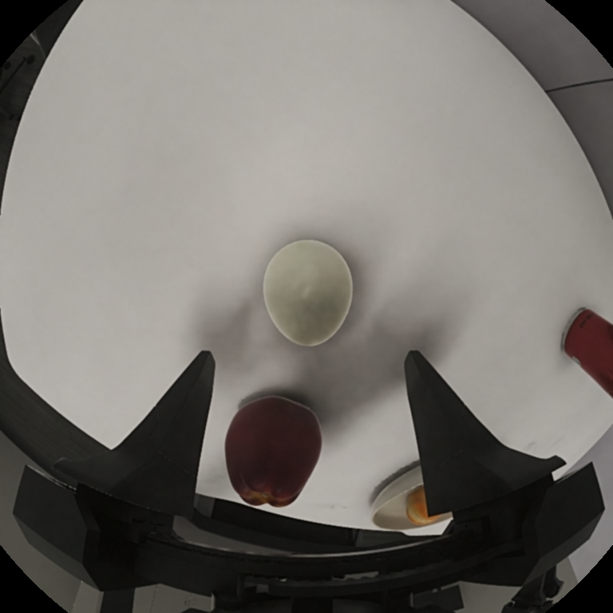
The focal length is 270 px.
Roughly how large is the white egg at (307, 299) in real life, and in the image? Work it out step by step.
Actual span ≈ 5.5 cm
Endpoints: (307, 240), (307, 345)
Apparent span = 345 - 240 = 105 px
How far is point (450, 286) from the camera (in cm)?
16.9
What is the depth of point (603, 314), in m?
0.178
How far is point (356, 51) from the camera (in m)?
0.106
